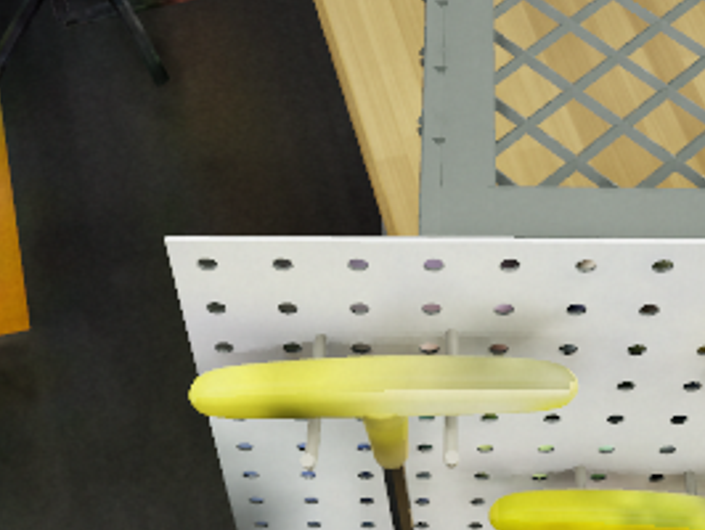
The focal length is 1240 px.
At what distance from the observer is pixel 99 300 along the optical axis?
1761mm

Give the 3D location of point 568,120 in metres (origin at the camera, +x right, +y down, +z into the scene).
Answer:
(0.169, -0.112, 0.976)

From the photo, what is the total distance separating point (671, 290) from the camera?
1.383 feet

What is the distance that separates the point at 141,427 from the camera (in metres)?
1.639

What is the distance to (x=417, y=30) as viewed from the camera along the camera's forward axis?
1038 mm

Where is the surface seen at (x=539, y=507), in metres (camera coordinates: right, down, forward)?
(0.075, 0.097, 0.489)

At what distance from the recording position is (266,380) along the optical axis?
1.365 ft

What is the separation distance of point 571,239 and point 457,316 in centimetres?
5.5

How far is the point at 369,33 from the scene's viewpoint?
3.407 ft

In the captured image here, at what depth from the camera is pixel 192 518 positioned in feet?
5.118

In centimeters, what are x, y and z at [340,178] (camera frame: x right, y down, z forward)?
(-1.8, -12.8, 187.6)

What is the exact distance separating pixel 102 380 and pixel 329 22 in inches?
31.41

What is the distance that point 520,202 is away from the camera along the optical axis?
0.419m

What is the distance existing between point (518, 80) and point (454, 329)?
1.941 feet

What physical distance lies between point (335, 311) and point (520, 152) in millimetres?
549

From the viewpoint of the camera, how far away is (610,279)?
418 millimetres
